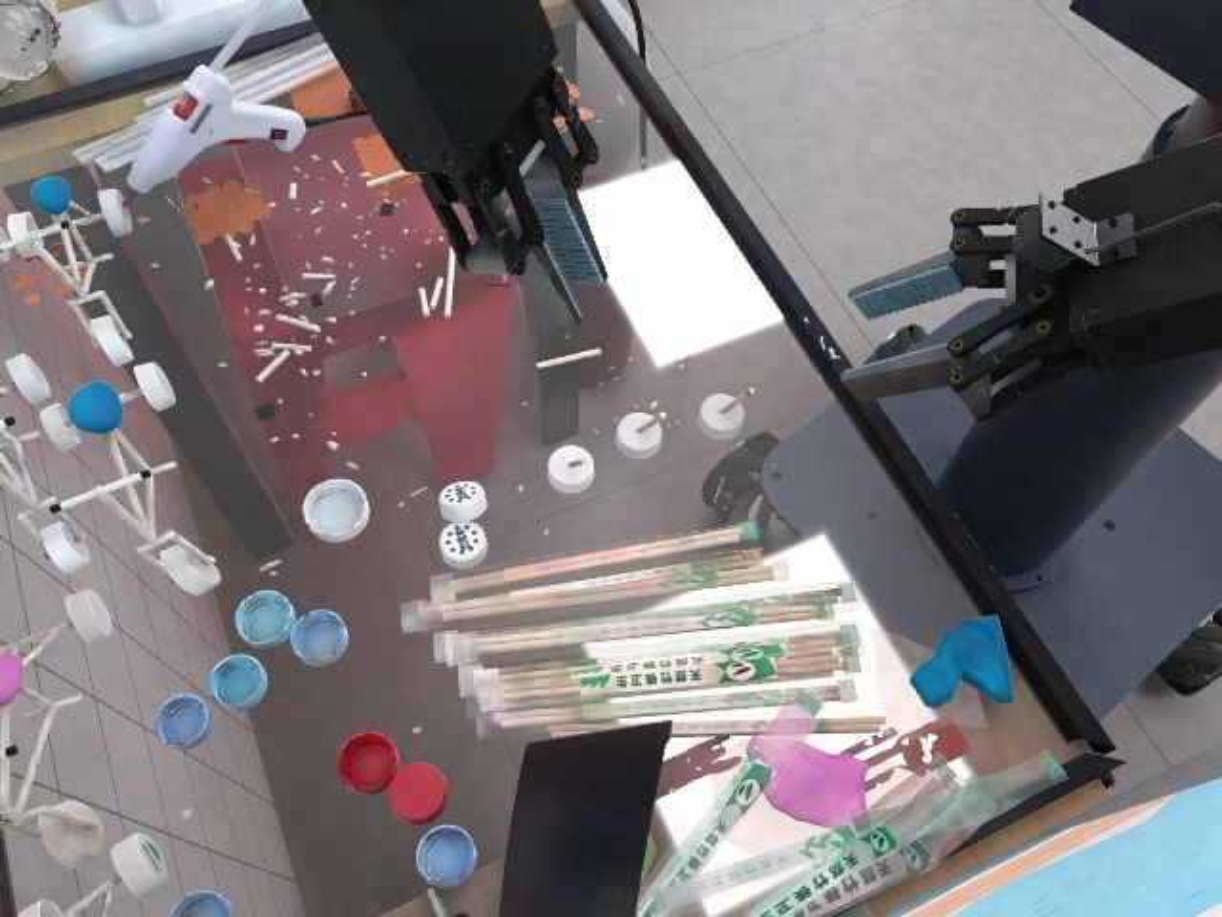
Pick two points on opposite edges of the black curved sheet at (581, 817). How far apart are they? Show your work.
Real size ~ 7.2 cm
Opposite edges: (513, 809), (650, 827)
Apparent size = sqrt((650 - 513)**2 + (827 - 809)**2) = 138 px
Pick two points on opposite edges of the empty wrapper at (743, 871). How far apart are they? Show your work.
Real size ~ 12.0 cm
Opposite edges: (647, 905), (862, 830)
Apparent size = sqrt((862 - 647)**2 + (905 - 830)**2) = 228 px
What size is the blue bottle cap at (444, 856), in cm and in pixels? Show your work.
Real size ~ 3.1 cm
Opposite edges: (416, 856), (475, 856)
Apparent size = 475 - 416 = 59 px
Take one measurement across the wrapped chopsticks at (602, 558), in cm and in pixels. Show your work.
Real size ~ 20.9 cm
Opposite edges: (429, 589), (761, 530)
Apparent size = sqrt((761 - 429)**2 + (589 - 530)**2) = 337 px
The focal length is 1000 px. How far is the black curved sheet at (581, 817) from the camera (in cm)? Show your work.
Depth = focal length * real size / apparent size = 1000 * 7.2 / 138 = 52.2 cm
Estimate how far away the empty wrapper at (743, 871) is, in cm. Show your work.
Depth = focal length * real size / apparent size = 1000 * 12.0 / 228 = 52.6 cm
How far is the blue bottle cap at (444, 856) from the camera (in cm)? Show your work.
Depth = focal length * real size / apparent size = 1000 * 3.1 / 59 = 52.5 cm
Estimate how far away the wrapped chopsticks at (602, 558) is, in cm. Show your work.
Depth = focal length * real size / apparent size = 1000 * 20.9 / 337 = 62.0 cm
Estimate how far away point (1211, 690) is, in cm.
140.1
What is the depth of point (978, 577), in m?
0.61
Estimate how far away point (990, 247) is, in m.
0.53
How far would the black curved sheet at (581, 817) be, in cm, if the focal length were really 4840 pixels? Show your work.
Depth = focal length * real size / apparent size = 4840 * 7.2 / 138 = 252.5 cm
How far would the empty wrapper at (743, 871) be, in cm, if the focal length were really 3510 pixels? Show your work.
Depth = focal length * real size / apparent size = 3510 * 12.0 / 228 = 184.7 cm
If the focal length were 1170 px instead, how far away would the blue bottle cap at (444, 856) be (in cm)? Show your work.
Depth = focal length * real size / apparent size = 1170 * 3.1 / 59 = 61.5 cm
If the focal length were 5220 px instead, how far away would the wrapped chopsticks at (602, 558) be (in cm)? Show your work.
Depth = focal length * real size / apparent size = 5220 * 20.9 / 337 = 323.7 cm
